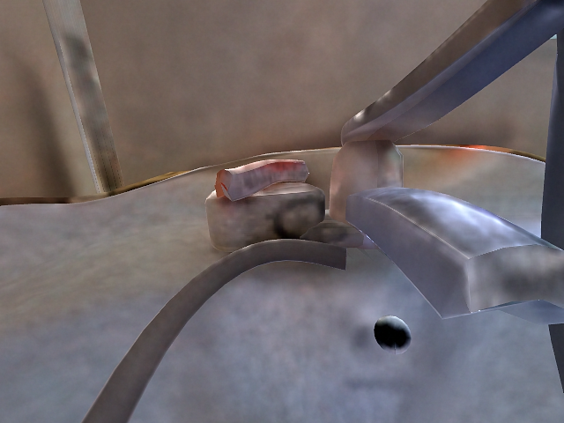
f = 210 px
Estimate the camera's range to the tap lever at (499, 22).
3.9 centimeters
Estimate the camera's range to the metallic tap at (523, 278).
4.2 centimeters
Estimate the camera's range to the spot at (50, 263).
13.2 centimeters
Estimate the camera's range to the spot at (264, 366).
11.8 centimeters
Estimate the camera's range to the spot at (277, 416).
11.9 centimeters
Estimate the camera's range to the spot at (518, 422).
11.2 centimeters
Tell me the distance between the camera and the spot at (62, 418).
9.0 centimeters
